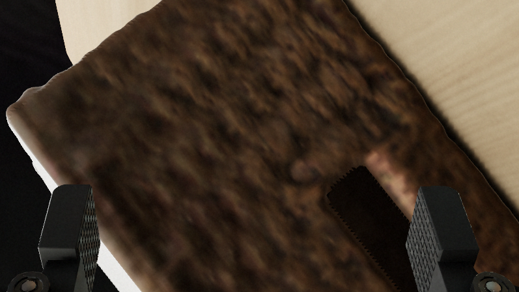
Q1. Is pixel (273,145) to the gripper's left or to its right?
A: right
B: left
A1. A

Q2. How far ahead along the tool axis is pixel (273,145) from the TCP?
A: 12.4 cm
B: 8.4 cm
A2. B

